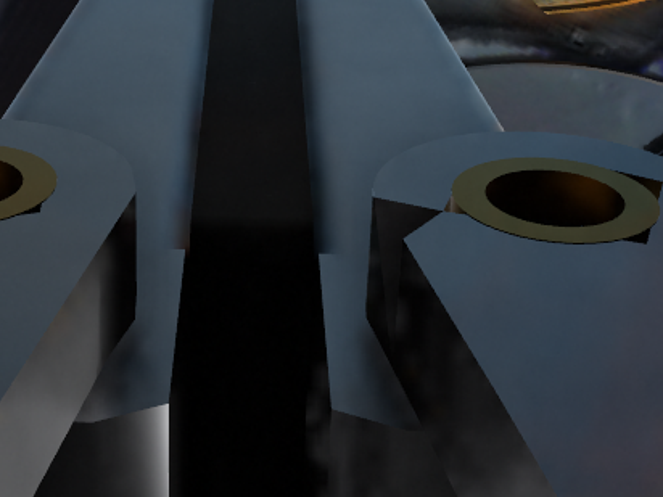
10 cm: is the surface at (x=256, y=197) farther than that from the camera? Return JSON. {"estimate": false}
Need depth of the surface at (x=527, y=28) from the camera. (Unit: centimetres) Return JSON. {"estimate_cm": 15.3}
How far does the camera sit from the surface at (x=390, y=23)? (Unit: centimetres) Return JSON. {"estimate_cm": 7.1}
How much distance separates the camera from the surface at (x=287, y=478)? (Unit: centimetres) Return JSON. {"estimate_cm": 5.6}
how far away is the surface at (x=520, y=258) from the camera in this shot
(Unit: centimetres) Return JSON. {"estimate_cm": 3.8}
Order the surface at (x=527, y=65) and the surface at (x=269, y=301) by distance to the camera: which is closest? Return JSON. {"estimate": "surface at (x=269, y=301)"}
